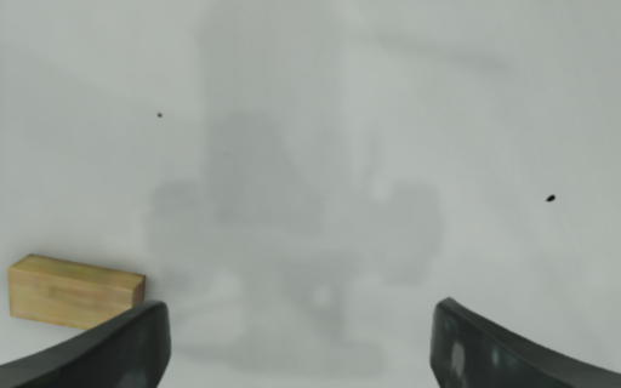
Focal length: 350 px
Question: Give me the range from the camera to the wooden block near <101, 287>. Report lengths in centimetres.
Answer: 17.4 centimetres

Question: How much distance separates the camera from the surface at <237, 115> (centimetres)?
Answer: 16.2 centimetres

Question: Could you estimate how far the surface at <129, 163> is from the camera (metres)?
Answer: 0.170 metres

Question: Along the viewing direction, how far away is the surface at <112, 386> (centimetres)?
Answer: 8.5 centimetres

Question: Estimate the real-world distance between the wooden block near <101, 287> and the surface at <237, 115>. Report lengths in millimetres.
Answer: 108 millimetres

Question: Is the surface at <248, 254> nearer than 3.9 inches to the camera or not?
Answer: nope

